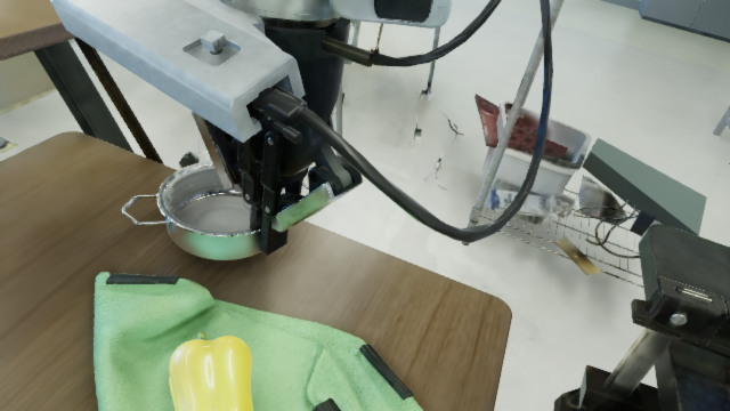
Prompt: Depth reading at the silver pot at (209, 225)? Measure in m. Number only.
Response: 0.425

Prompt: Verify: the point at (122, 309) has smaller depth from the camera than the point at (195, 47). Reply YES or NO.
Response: NO

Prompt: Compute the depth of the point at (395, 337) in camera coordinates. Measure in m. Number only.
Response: 0.391

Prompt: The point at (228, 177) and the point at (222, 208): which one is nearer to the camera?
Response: point at (228, 177)

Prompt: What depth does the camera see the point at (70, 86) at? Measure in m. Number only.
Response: 0.510

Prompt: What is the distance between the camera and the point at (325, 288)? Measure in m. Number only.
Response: 0.418

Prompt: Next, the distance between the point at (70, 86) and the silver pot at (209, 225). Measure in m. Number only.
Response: 0.219

